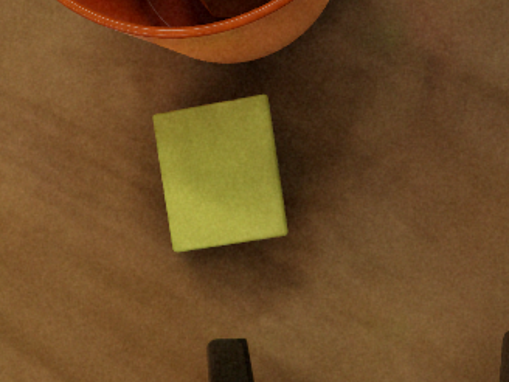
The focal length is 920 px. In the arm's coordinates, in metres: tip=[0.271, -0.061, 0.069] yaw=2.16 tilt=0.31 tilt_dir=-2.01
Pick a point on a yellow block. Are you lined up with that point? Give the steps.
Yellow block: pixel (208, 159)
Spot straight below the gripper: (359, 330)
Error right in the image ~ -0.036 m
Error up in the image ~ 0.046 m
Image right, in the arm's axes = (cos(yaw), sin(yaw)) = (cos(2.16), sin(2.16)) = (-0.556, 0.831)
Image up, in the arm's axes = (-sin(yaw), cos(yaw)) = (-0.831, -0.556)
Move = error right * image right + error up * image up = -0.036 * (-0.556, 0.831) + 0.046 * (-0.831, -0.556) = (-0.018, -0.055) m
Target = tip + move = (0.271, -0.061) + (-0.018, -0.055) = (0.253, -0.116) m
Length of the move = sqrt((-0.018)**2 + (-0.055)**2) = 0.058 m
Lined up (within 0.02 m)? 0.058 >= 0.02, so no
